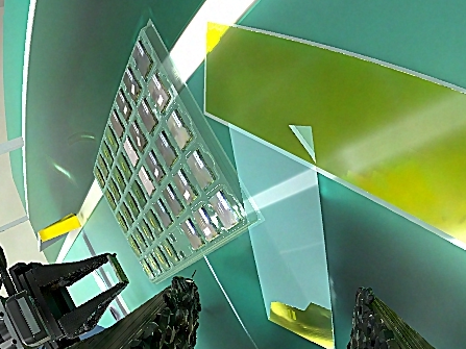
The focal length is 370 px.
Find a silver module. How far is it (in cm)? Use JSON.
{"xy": [227, 219], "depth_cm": 30.5}
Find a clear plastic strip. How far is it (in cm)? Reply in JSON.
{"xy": [277, 248], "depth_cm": 28.8}
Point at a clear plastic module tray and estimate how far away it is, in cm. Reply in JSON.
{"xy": [179, 244], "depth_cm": 40.3}
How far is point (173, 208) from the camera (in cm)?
36.9
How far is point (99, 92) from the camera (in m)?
0.444
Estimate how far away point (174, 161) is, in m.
0.338
